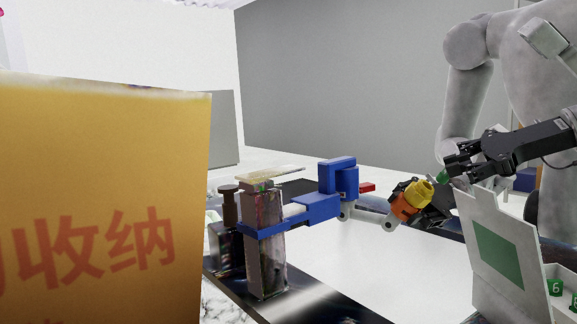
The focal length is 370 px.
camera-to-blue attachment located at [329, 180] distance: 0.572 m
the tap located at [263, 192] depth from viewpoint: 0.487 m
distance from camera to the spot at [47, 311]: 0.423 m
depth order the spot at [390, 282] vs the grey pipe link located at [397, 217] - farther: The spot at [390, 282]
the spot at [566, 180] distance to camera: 0.715 m
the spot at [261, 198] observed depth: 0.476 m
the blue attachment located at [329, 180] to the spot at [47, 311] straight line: 0.398 m
